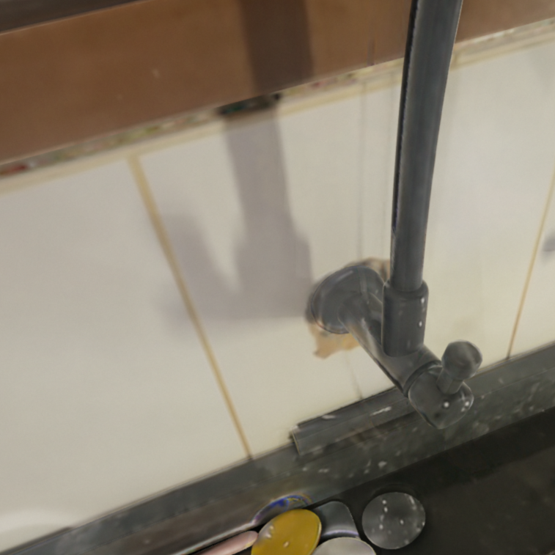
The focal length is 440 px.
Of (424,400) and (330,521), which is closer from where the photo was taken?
(424,400)

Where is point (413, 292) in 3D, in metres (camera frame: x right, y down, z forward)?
(0.067, 0.008, 0.218)

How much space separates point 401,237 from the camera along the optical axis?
0.200 meters

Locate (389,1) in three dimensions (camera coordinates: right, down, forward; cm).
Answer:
(4.7, -11.6, 18.6)

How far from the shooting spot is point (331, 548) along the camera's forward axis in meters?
0.368

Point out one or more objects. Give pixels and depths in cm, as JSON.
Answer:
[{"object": "dark grey tap", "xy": [449, 393], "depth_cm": 21.6}, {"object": "pink utensil", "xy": [238, 539], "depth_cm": 38.3}]

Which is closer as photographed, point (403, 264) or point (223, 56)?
point (223, 56)

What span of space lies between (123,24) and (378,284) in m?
0.198

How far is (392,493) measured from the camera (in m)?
0.392

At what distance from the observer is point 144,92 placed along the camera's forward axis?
0.178 m

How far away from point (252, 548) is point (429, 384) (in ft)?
0.836

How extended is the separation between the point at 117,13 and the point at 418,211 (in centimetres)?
14.0

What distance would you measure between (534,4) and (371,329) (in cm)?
17.8

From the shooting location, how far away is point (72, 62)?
0.165 m

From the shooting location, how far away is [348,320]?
274 mm

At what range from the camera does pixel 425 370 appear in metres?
0.236

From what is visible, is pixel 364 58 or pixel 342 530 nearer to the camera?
pixel 364 58

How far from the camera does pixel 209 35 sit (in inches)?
6.82
